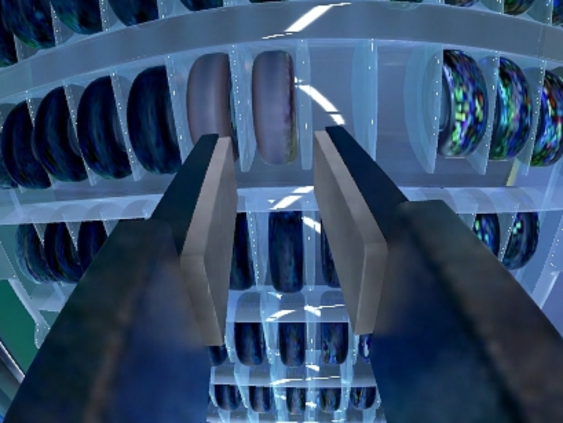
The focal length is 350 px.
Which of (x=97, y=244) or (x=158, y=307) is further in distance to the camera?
(x=97, y=244)

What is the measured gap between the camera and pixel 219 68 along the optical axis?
0.109 m

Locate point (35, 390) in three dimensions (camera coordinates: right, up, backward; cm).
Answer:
(-1.8, -1.3, -1.8)

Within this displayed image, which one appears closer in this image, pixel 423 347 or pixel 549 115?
pixel 423 347

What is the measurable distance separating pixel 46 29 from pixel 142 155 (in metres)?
0.066

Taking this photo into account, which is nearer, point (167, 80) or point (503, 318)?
point (503, 318)

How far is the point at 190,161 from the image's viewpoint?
0.068 meters

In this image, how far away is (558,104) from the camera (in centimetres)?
10.1

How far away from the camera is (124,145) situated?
0.434ft

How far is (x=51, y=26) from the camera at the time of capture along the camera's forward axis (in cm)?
10.2

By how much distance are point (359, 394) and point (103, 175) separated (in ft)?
0.633

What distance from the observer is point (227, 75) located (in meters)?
0.112

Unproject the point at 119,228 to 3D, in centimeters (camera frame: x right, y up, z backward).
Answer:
(-1.8, -0.2, -3.7)

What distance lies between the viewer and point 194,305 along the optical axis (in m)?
0.046

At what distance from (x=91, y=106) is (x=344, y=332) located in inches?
6.08

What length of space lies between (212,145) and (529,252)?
0.481ft

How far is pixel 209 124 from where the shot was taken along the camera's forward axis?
4.33 inches

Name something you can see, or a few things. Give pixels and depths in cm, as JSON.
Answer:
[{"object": "black wheel", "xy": [275, 73], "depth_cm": 10.7}, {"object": "tray wheel", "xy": [17, 2], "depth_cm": 8.4}]
